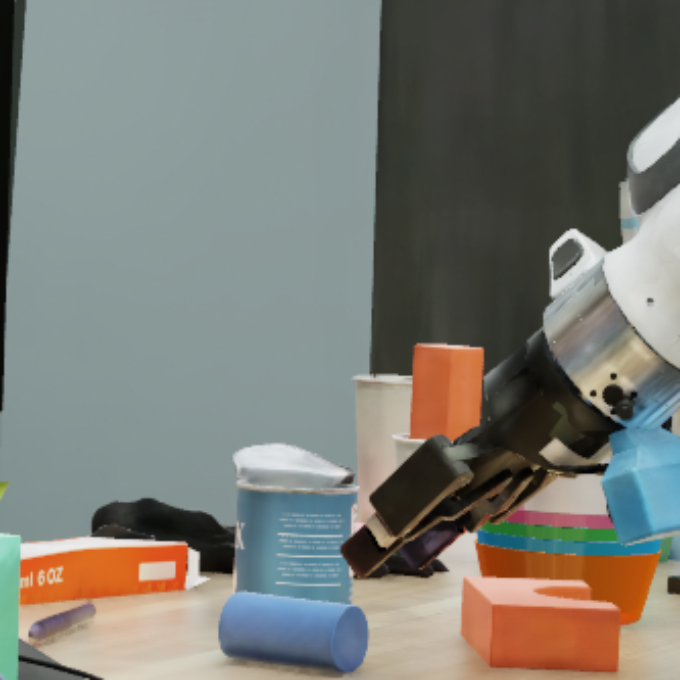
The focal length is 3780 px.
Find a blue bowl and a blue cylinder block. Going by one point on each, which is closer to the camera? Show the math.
Blue bowl: at (556, 544), depth ≈ 237.4 cm
Blue cylinder block: at (295, 640), depth ≈ 212.2 cm
Compare the depths: 212.2 < 237.4
Closer: blue cylinder block
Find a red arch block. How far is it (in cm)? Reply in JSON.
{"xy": [509, 609], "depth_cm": 218.2}
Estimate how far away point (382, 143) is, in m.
3.408
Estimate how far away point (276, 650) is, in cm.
213.1
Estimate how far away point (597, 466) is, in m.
2.021
